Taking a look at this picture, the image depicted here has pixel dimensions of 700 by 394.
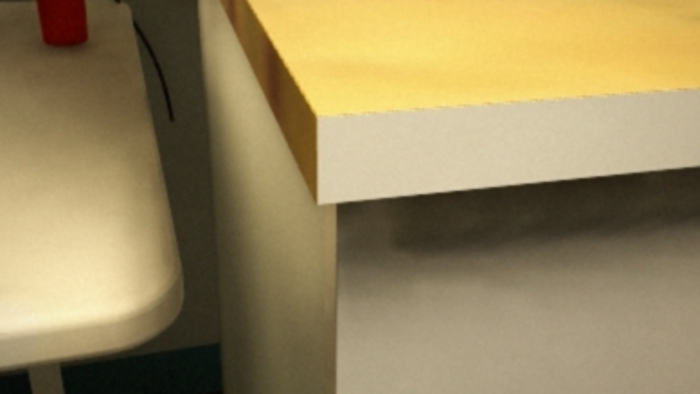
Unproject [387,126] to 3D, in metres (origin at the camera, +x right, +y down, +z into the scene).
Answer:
(0.011, -0.020, 0.232)

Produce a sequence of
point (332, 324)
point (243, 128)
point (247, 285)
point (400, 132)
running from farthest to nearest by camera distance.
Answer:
point (247, 285) > point (243, 128) > point (332, 324) > point (400, 132)

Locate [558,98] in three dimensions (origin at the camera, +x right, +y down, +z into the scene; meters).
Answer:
(0.062, -0.029, 0.242)

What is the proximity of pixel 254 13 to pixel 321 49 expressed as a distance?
0.190ft

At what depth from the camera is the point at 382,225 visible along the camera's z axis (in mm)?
270

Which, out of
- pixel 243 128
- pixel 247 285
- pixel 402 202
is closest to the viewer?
pixel 402 202

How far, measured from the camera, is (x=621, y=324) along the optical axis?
318 mm

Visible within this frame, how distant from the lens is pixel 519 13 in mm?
333

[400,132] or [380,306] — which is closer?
[400,132]

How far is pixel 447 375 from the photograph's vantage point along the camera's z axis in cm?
30.6

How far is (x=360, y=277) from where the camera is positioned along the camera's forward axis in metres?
0.277

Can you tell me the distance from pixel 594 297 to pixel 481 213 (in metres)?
0.065

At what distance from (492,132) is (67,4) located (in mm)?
750

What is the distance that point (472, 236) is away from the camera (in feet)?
0.923

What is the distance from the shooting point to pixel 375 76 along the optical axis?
256 mm

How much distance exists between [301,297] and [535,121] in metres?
0.153

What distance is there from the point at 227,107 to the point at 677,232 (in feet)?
1.256

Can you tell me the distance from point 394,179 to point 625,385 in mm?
159

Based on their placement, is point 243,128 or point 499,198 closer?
point 499,198

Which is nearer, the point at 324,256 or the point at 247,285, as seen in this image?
the point at 324,256

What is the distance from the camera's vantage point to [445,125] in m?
0.236

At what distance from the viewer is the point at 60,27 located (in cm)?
88.7

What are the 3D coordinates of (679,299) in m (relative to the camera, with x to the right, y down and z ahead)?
(0.129, 0.040, 0.319)
